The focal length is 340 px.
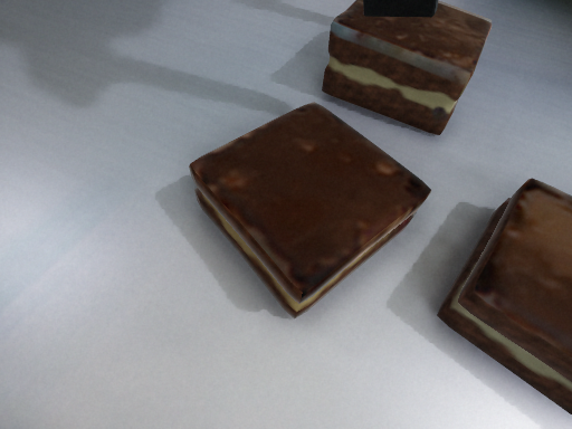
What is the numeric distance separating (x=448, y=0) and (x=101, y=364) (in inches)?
10.87

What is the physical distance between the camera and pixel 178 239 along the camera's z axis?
0.12 m

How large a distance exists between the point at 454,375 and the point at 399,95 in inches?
4.34

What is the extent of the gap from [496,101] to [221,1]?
6.52 inches

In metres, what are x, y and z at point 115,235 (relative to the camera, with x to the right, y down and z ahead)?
(-0.059, 0.007, 0.118)

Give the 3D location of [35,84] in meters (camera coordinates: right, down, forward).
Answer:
(-0.115, -0.060, 0.158)

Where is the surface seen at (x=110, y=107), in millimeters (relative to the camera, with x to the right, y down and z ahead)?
(-78, -47, 153)

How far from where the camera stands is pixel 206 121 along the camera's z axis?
152mm

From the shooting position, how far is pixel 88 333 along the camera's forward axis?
0.330ft

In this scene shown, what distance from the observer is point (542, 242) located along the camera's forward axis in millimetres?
101

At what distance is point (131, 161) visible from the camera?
13.7cm

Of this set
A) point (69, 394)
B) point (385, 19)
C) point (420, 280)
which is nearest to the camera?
point (69, 394)

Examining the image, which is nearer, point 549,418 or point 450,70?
point 549,418

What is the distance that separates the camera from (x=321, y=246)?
0.310ft

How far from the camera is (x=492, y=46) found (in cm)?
20.0

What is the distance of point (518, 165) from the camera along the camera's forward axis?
14.8cm

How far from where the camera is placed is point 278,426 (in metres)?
0.09

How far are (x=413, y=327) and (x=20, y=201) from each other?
142 millimetres

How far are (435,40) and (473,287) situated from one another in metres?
0.10

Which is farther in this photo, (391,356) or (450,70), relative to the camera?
(450,70)

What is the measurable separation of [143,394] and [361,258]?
0.240ft

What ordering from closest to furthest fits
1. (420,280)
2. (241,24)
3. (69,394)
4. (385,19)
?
1. (69,394)
2. (420,280)
3. (385,19)
4. (241,24)

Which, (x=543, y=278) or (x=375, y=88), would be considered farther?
(x=375, y=88)
